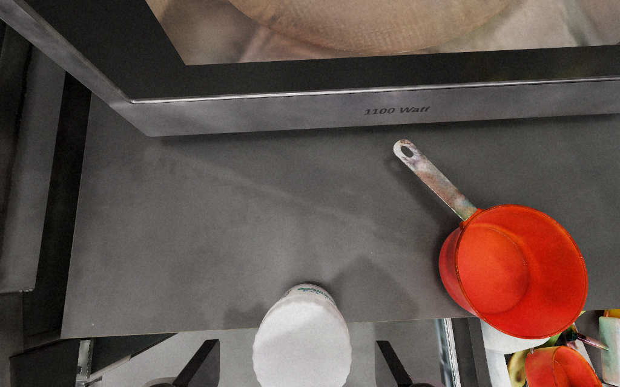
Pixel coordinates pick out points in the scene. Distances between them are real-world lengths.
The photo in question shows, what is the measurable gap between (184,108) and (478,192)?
0.872ft

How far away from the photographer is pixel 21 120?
0.240 m

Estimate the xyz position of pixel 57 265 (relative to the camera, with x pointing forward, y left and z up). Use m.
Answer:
(0.271, 0.229, -0.066)

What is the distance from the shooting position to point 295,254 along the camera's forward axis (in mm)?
269

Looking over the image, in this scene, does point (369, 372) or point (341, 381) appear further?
point (369, 372)

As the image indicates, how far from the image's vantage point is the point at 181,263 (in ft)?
0.879

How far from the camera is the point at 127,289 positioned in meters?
0.263

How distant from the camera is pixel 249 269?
0.873 ft

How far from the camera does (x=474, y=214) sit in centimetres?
22.4

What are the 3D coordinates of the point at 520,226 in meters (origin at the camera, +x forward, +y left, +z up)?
(0.246, -0.173, -0.027)

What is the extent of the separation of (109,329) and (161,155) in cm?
16.1

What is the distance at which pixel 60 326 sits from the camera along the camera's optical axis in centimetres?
27.1

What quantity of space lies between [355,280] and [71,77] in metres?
0.341

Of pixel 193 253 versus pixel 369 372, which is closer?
pixel 193 253

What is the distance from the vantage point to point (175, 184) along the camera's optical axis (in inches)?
11.23

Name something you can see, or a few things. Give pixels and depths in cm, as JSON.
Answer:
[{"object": "red cup", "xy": [513, 289], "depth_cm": 25.5}]

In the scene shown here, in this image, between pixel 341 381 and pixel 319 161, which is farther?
pixel 319 161

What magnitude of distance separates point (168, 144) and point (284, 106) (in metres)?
0.137
